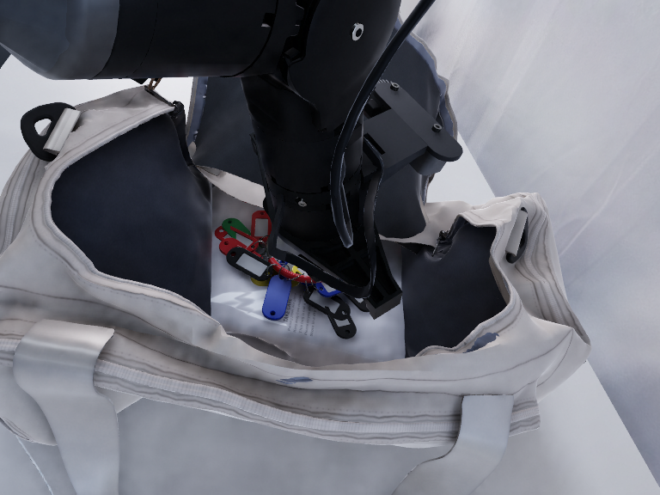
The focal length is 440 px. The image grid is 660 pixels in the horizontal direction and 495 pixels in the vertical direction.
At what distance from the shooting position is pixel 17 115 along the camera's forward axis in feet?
1.814

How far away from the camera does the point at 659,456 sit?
0.487m

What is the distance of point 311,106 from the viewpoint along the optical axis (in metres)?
0.180

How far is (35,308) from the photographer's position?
0.243 metres

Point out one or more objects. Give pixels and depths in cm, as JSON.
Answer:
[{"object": "beige duffel bag", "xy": [119, 250], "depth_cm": 31.1}]

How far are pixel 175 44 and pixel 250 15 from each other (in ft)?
0.079

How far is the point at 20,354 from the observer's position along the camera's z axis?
217 millimetres

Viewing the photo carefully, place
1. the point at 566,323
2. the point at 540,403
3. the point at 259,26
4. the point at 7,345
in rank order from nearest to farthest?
the point at 259,26
the point at 7,345
the point at 566,323
the point at 540,403

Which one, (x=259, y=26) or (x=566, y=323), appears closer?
(x=259, y=26)

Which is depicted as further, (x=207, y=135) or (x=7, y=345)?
(x=207, y=135)

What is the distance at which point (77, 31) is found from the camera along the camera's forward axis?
99 millimetres

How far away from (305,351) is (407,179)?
197 millimetres

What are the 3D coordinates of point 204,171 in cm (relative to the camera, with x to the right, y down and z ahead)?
(-12.4, -7.5, 44.0)

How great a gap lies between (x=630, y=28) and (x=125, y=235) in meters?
0.650

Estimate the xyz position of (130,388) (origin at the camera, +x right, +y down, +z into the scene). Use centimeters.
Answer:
(-10.3, 7.2, 22.8)

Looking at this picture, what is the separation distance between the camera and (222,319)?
1.220ft

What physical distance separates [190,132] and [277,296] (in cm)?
19.9

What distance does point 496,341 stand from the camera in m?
0.267
